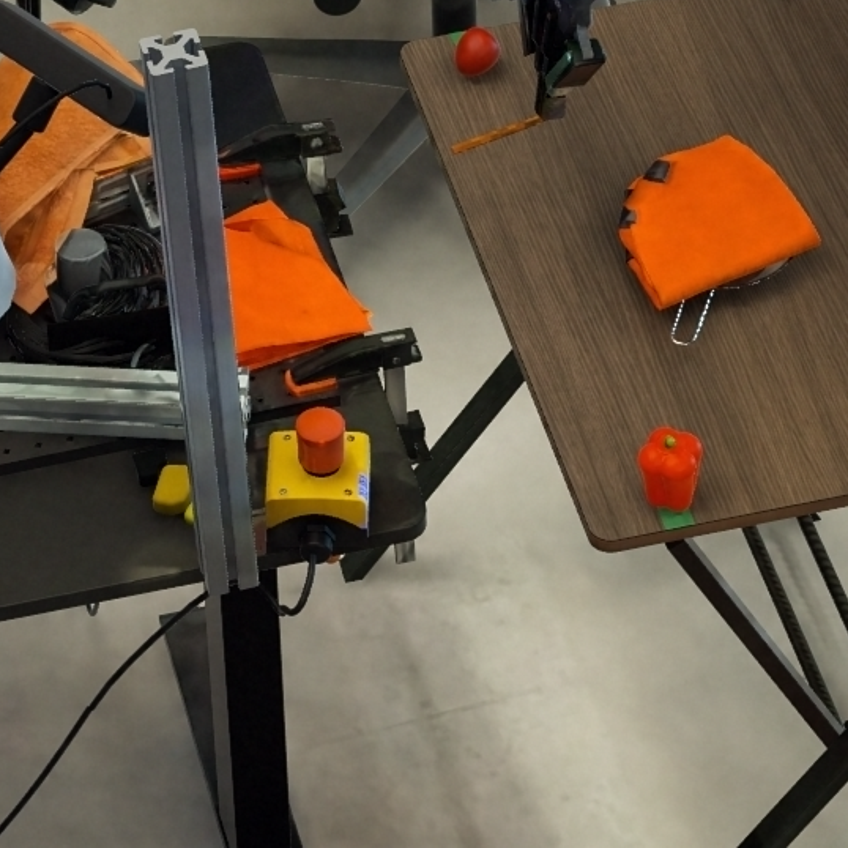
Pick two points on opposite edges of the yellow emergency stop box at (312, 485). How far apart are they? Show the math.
Actual size ≈ 7.8 cm
Edges: (266, 485), (370, 485)
Apparent size = 370 - 266 = 104 px
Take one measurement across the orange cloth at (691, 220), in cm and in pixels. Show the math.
Actual size ≈ 14.8 cm
Edges: (625, 248), (784, 183)
Apparent size = √((784 - 625)² + (248 - 183)²) = 172 px
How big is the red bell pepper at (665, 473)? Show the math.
Actual size ≈ 6.4 cm
Edges: (658, 507), (676, 430)
Apparent size = √((676 - 658)² + (507 - 430)²) = 79 px
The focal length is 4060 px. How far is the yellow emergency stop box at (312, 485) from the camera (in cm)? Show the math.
Distance = focal length · actual size / apparent size = 4060 · 7.8 / 104 = 304.5 cm
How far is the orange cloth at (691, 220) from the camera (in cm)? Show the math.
Distance = focal length · actual size / apparent size = 4060 · 14.8 / 172 = 349.3 cm
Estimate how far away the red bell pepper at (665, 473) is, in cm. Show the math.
Distance = focal length · actual size / apparent size = 4060 · 6.4 / 79 = 328.9 cm
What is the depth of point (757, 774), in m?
3.881
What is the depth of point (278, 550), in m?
3.092
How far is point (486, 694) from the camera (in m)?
3.955
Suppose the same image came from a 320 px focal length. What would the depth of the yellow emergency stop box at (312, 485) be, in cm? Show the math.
Distance = focal length · actual size / apparent size = 320 · 7.8 / 104 = 24.0 cm
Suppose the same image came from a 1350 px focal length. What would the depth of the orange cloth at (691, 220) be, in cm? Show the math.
Distance = focal length · actual size / apparent size = 1350 · 14.8 / 172 = 116.2 cm
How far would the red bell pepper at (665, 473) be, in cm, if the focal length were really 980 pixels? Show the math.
Distance = focal length · actual size / apparent size = 980 · 6.4 / 79 = 79.4 cm
